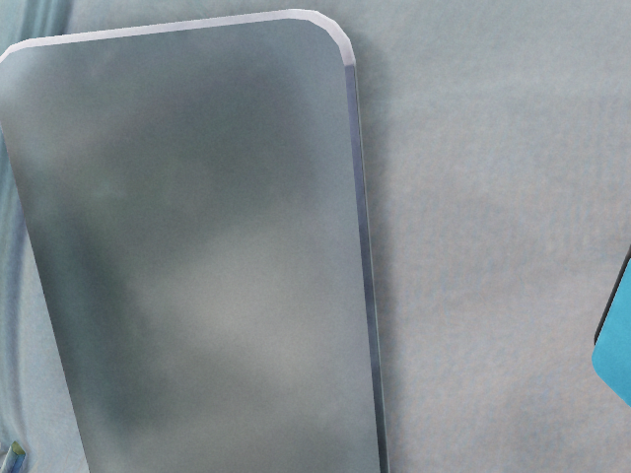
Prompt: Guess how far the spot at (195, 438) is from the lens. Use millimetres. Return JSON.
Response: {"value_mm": 161}

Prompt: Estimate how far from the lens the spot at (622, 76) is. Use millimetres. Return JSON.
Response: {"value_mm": 136}

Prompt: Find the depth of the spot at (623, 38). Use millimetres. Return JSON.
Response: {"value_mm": 135}

